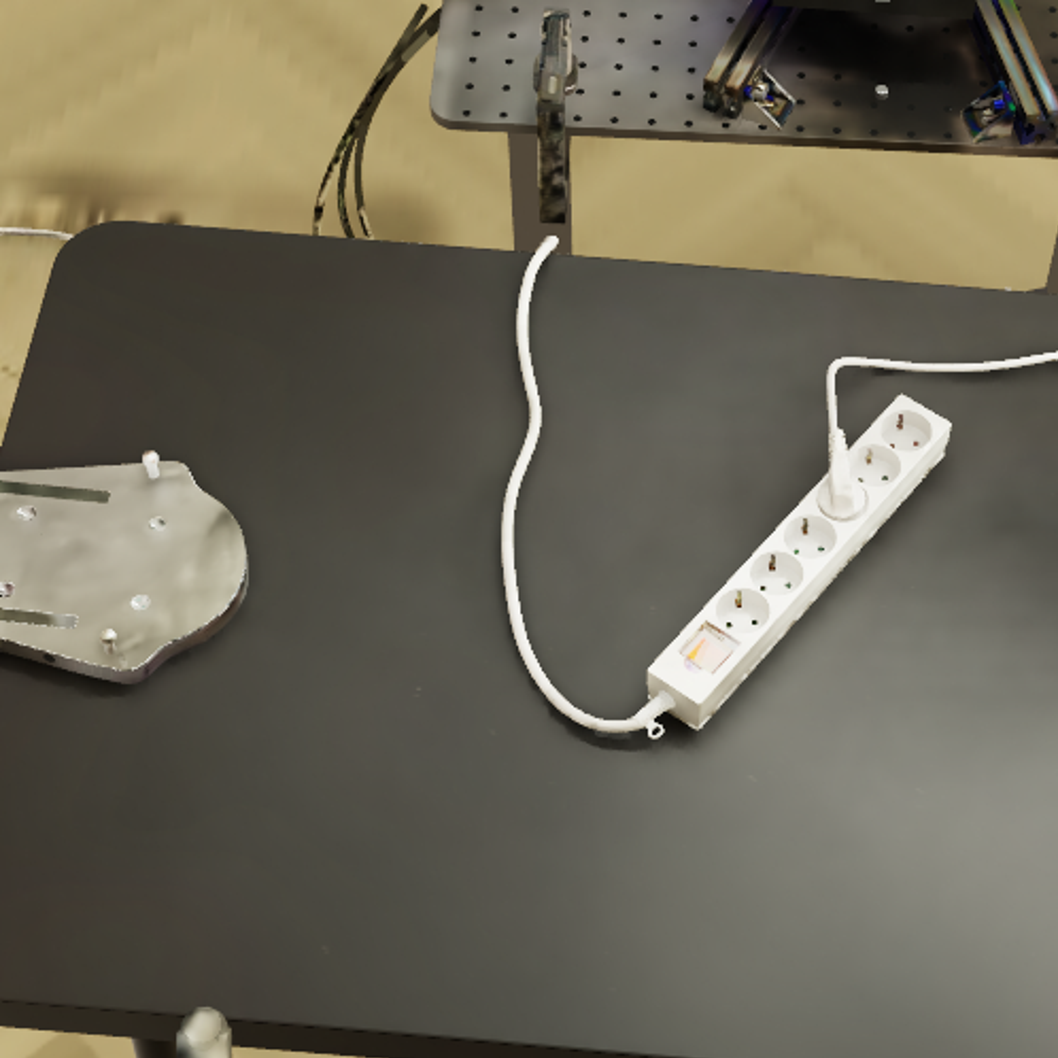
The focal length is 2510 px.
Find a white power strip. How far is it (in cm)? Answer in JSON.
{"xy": [880, 462], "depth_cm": 192.0}
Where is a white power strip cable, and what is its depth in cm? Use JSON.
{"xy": [506, 540], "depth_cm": 188.2}
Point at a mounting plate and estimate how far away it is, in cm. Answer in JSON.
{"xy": [86, 536], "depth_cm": 187.1}
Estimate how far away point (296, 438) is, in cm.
194.8
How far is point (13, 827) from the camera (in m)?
1.764
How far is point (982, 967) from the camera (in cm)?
172.2
